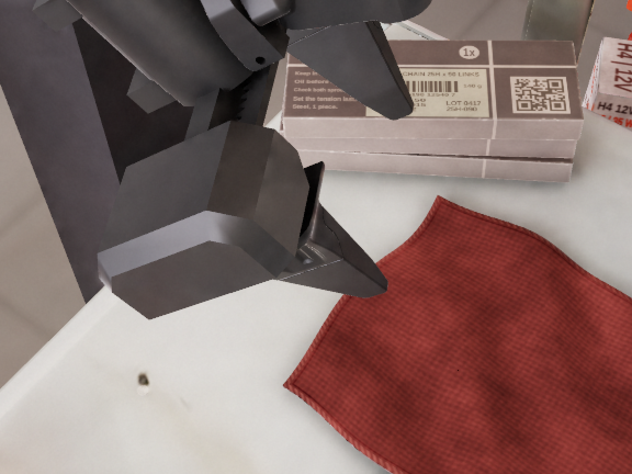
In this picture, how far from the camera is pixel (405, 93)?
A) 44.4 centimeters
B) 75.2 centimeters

A)

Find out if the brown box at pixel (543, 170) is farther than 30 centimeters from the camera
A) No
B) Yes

B)

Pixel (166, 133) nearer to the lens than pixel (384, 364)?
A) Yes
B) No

B)

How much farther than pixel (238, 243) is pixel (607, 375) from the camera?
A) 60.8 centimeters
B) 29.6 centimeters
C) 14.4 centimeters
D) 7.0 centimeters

C)

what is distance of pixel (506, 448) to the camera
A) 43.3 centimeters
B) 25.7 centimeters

A)

